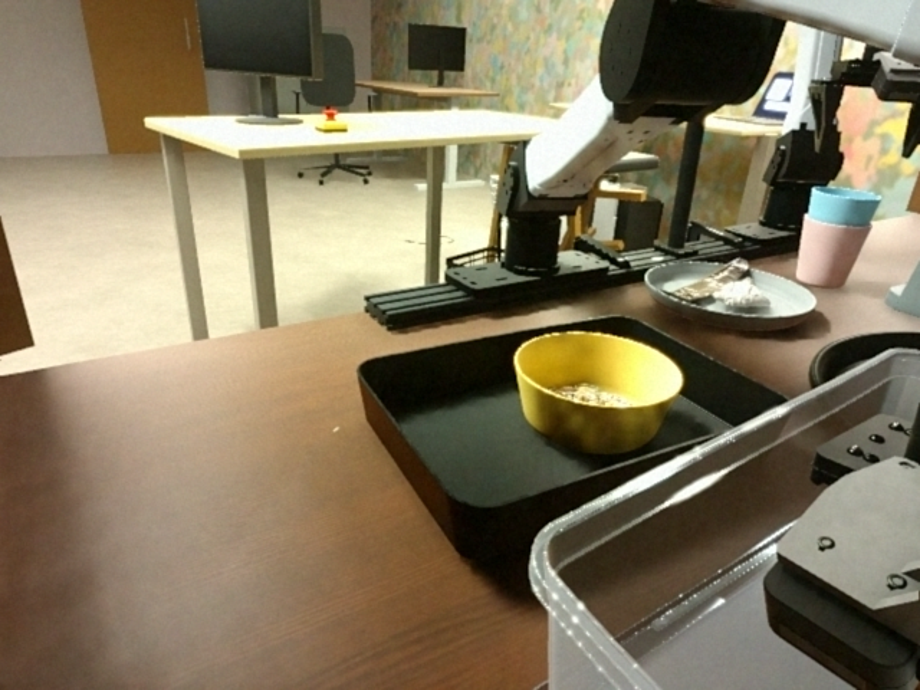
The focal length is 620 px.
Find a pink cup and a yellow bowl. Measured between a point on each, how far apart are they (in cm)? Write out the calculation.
Pink cup: pixel (838, 246), depth ≈ 76.3 cm
Yellow bowl: pixel (568, 416), depth ≈ 40.9 cm
Difference across the image ≈ 43.2 cm
Depth difference = 76.3 − 40.9 = 35.4 cm
Straight-line distance = √(difference across the image² + depth difference²) = √(43.2² + 35.4²) = 55.9 cm
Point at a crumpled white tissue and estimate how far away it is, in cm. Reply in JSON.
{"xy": [739, 293], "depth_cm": 69.2}
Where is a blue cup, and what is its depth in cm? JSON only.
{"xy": [830, 206], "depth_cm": 75.4}
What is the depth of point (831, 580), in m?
0.187
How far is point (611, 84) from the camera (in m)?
0.403
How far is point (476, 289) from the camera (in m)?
0.647
